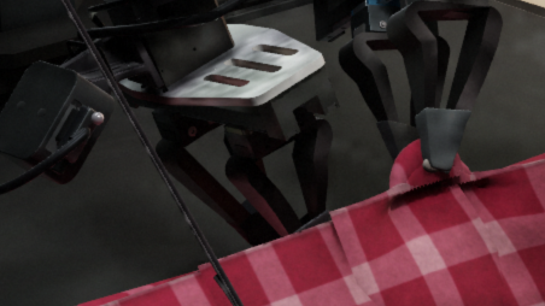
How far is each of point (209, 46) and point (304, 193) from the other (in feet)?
0.291

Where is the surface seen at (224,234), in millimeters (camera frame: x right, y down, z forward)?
(-25, 42, 1356)

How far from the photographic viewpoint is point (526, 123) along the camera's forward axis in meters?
1.490

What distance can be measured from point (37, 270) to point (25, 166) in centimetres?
12.9

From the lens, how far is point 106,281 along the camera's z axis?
130.6cm

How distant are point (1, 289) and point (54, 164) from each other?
0.151 metres

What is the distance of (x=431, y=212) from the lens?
4.040ft

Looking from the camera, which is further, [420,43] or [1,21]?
[1,21]

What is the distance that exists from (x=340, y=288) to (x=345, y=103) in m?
0.362

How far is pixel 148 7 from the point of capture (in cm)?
121.2

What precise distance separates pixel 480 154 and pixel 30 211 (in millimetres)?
250

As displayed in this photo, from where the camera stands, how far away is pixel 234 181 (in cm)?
123.5

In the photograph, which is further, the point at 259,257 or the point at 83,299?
the point at 83,299

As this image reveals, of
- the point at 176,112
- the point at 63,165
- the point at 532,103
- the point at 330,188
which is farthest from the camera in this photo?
the point at 532,103

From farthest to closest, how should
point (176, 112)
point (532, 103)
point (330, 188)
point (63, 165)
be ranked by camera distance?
1. point (532, 103)
2. point (330, 188)
3. point (176, 112)
4. point (63, 165)

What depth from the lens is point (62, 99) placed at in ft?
3.891

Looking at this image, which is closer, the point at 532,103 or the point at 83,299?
the point at 83,299

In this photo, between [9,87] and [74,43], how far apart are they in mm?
341

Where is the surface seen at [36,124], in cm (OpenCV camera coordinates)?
(-10.7, -1.3, 119.1)

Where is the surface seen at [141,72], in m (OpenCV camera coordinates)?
(-0.060, -0.037, 1.214)

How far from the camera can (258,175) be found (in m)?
1.224

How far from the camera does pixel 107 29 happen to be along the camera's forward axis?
1207mm

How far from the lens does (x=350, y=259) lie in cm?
119.4
